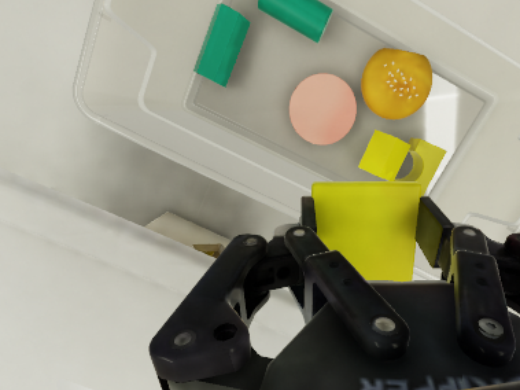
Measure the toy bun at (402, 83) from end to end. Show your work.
Physical size ≈ 6.7 cm
Endpoints: (361, 83), (432, 83)
Size in the image = 432 - 361 = 71 px
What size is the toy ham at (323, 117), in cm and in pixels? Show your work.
Physical size ≈ 6.5 cm
Endpoints: (323, 73), (323, 144)
Size in the image = 144 - 73 = 71 px
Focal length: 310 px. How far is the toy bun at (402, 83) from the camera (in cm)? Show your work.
Depth = focal length · physical size / size in the image = 310 · 6.7 / 71 = 29.3 cm
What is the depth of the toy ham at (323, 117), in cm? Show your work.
Depth = focal length · physical size / size in the image = 310 · 6.5 / 71 = 28.4 cm
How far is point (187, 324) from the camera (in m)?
0.08
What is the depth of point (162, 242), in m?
0.21
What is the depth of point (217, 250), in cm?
34.2
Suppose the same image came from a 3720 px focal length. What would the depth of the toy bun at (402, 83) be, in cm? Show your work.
Depth = focal length · physical size / size in the image = 3720 · 6.7 / 71 = 351.0 cm
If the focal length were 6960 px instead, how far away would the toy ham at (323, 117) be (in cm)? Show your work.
Depth = focal length · physical size / size in the image = 6960 · 6.5 / 71 = 637.2 cm
